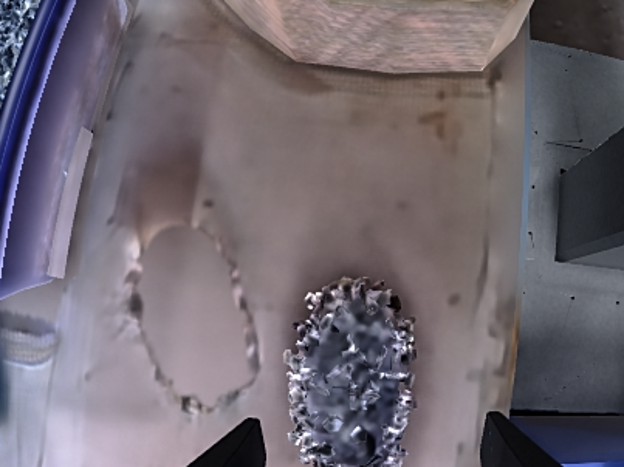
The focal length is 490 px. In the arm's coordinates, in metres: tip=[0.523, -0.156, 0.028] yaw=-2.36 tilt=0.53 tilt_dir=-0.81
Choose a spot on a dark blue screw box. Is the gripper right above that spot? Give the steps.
Dark blue screw box: at (39, 153)
Spot straight below the gripper: (372, 420)
Error right in the picture ≈ -0.101 m
Error up in the picture ≈ 0.070 m
Picture right, in the arm's axes = (cos(yaw), sin(yaw)) = (cos(-2.36), sin(-2.36)) = (-0.710, -0.704)
Picture up, in the arm's axes = (-sin(yaw), cos(yaw)) = (0.704, -0.710)
Move = error right · picture right + error up · picture up = -0.101 · (-0.710, -0.704) + 0.070 · (0.704, -0.710) = (0.121, 0.021) m
Goal = tip + move = (0.523, -0.156) + (0.121, 0.021) = (0.644, -0.135) m
Distance to move = √(0.121² + 0.021²) = 0.123 m
Lined up (within 0.02 m)? 0.123 ≥ 0.02, so no
